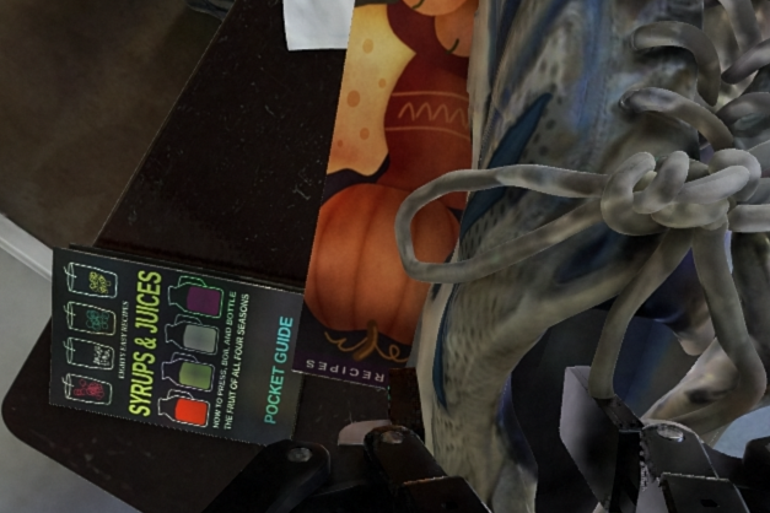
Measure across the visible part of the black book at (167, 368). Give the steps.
Physical span ≈ 14.6 cm
Endpoints: (157, 424), (188, 265)
Span in the image = √((188 − 157)² + (424 − 265)²) = 162 px
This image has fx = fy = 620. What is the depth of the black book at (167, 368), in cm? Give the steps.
Depth = focal length × physical span / span in the image = 620 × 14.6 / 162 = 55.9 cm
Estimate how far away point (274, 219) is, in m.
0.518
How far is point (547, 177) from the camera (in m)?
0.140
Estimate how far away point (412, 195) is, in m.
0.178
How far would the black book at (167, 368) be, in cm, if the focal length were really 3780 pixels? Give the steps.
Depth = focal length × physical span / span in the image = 3780 × 14.6 / 162 = 340.7 cm
